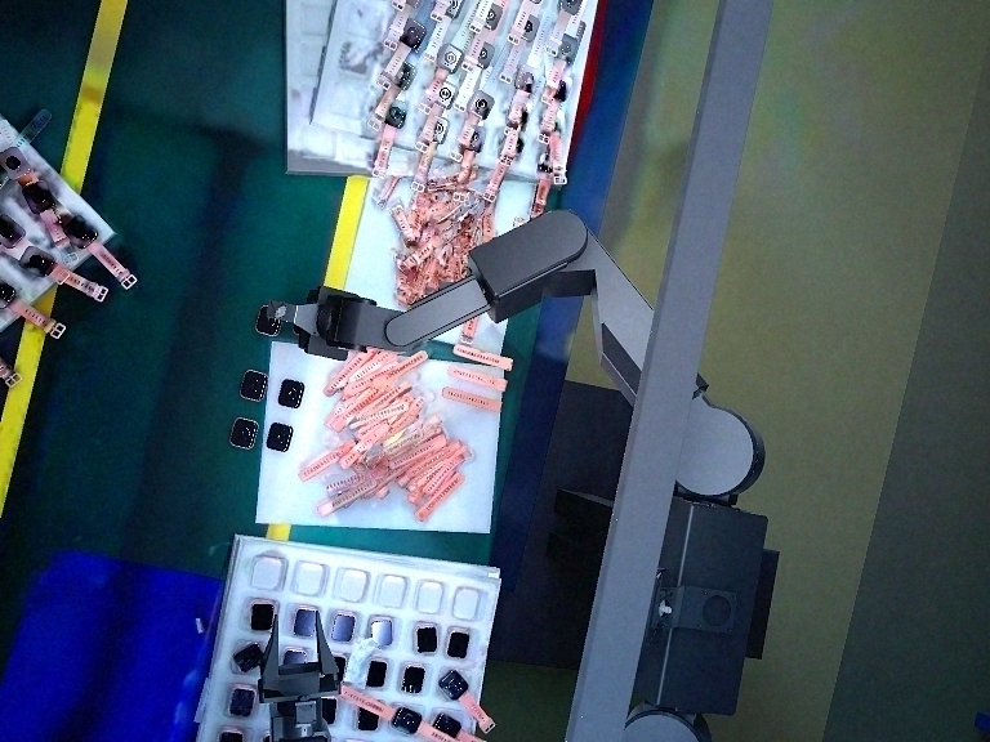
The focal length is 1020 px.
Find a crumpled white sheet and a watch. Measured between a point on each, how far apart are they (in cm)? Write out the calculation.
Crumpled white sheet: pixel (356, 669), depth ≈ 157.8 cm
Watch: pixel (407, 718), depth ≈ 159.5 cm
Gap in the image plane ≈ 11.3 cm
Depth gap = 159.5 − 157.8 = 1.7 cm
Total distance = √(gap in the image plane² + depth gap²) = √(11.3² + 1.7²) = 11.4 cm
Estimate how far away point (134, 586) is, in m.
1.540
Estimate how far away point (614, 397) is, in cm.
220.4
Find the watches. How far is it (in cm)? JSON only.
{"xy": [35, 187], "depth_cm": 148.2}
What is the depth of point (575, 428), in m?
2.181
